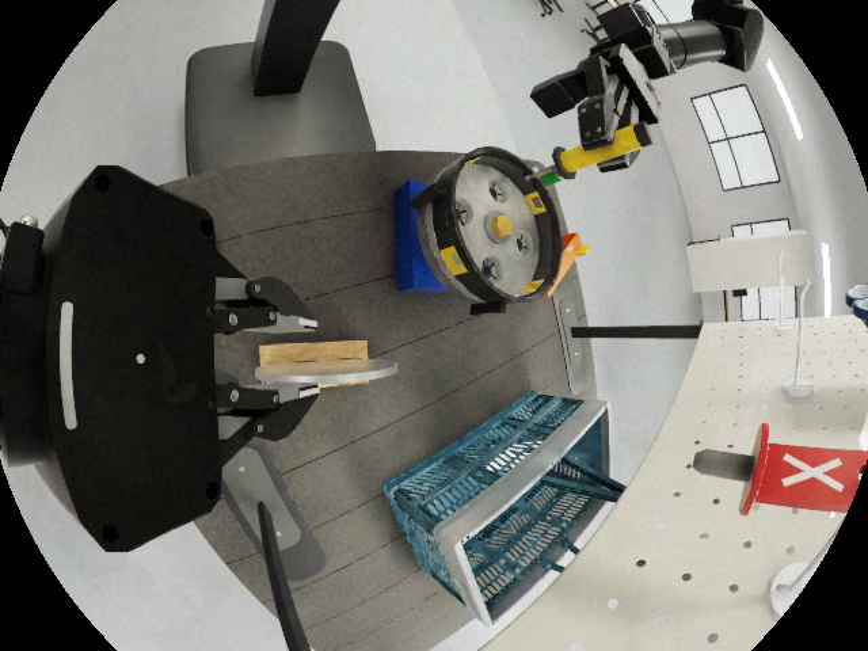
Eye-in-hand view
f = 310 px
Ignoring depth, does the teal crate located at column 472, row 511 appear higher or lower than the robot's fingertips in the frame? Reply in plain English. In the frame, the teal crate located at column 472, row 511 appears lower than the robot's fingertips.
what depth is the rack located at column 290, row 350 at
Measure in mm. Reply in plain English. That's 275 mm.
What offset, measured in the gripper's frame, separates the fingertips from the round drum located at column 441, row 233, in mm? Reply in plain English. Go 72 mm right, 97 mm up and 87 mm forward.
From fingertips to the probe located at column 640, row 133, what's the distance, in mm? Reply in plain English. Approximately 271 mm.
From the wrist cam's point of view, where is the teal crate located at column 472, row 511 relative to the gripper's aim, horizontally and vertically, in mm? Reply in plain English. Jog 98 mm right and 155 mm down.
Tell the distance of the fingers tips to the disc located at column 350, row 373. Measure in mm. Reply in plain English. I'd put it at 55 mm.
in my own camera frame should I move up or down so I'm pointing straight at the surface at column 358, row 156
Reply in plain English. Direction: up.
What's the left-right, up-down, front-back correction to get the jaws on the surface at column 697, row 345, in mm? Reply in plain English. 399 mm right, 3 mm up and 198 mm forward from the fingertips.
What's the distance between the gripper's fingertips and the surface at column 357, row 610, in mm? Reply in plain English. Distance is 432 mm.
